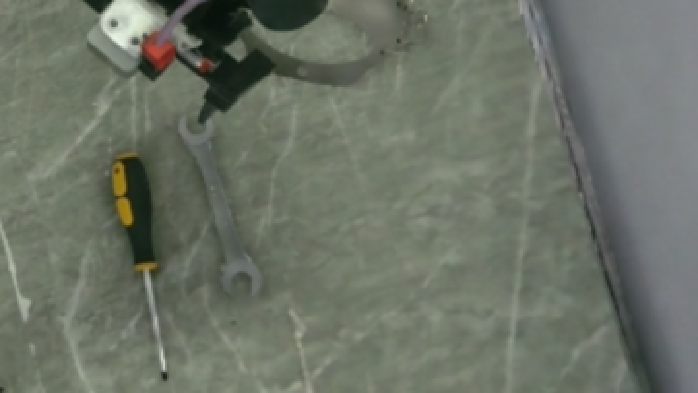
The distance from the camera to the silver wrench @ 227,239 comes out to 4.8 feet.
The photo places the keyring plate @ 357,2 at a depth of 5.0 feet.
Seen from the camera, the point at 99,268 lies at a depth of 4.7 feet.
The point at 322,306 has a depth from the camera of 4.8 feet.
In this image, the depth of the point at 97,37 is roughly 3.8 feet.
